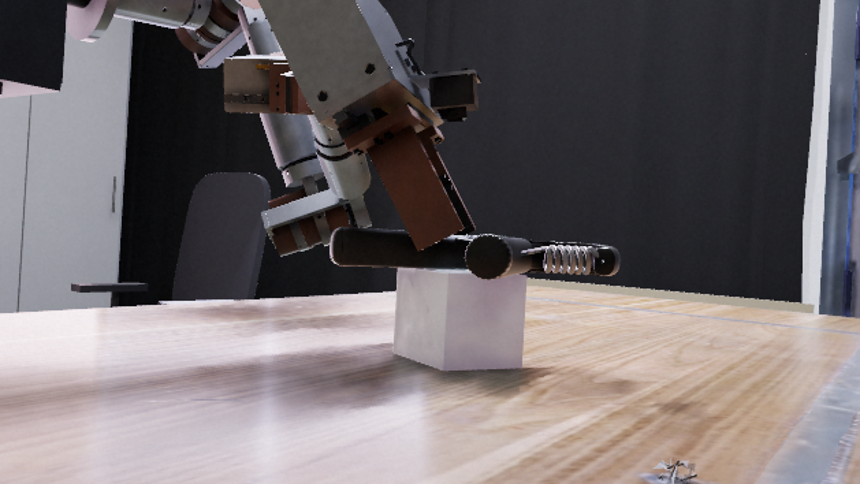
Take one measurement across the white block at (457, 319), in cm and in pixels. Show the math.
Real span ≈ 7.3 cm
Opposite edges: (395, 316), (524, 323)
Apparent span = sqrt((524 - 395)^2 + (323 - 316)^2) = 129 px
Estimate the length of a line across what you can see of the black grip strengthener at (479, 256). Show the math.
Real span ≈ 15.2 cm
Opposite edges: (329, 249), (619, 263)
Apparent span = sqrt((619 - 329)^2 + (263 - 249)^2) = 290 px
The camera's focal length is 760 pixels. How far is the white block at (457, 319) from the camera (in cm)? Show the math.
Distance = focal length * real span / apparent span = 760 * 7.3 / 129 = 43.0 cm
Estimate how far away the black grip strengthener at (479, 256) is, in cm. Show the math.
Distance = focal length * real span / apparent span = 760 * 15.2 / 290 = 39.8 cm
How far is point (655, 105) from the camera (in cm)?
211.2
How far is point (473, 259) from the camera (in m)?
0.372
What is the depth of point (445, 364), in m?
0.394
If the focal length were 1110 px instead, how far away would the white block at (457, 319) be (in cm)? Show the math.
Distance = focal length * real span / apparent span = 1110 * 7.3 / 129 = 62.8 cm
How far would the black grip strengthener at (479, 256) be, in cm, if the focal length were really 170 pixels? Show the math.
Distance = focal length * real span / apparent span = 170 * 15.2 / 290 = 8.9 cm
